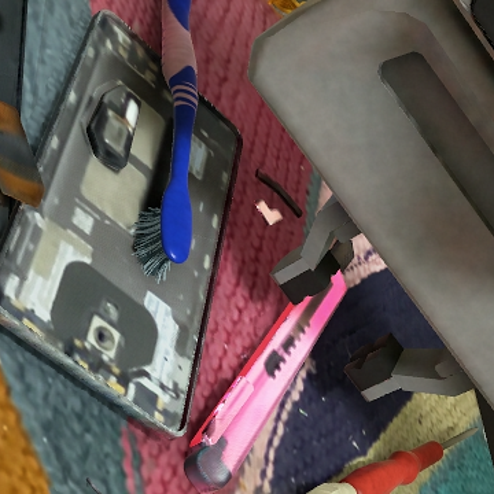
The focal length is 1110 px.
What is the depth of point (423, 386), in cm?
39.4
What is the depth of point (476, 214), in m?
0.35
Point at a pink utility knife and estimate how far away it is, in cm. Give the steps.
Location: (298, 339)
Edges: (262, 340), (301, 364)
Size in pixels = sqrt((301 - 262)^2 + (364 - 340)^2) = 46 px
Physical size ≈ 1.8 cm
Distance = focal length * physical size / size in pixels = 1110 * 1.8 / 46 = 43.4 cm
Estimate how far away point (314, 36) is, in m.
0.34
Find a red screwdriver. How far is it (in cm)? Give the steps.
Location: (404, 469)
Edges: (389, 455), (403, 485)
Size in pixels = sqrt((403 - 389)^2 + (485 - 455)^2) = 33 px
Physical size ≈ 1.3 cm
Distance = focal length * physical size / size in pixels = 1110 * 1.3 / 33 = 43.7 cm
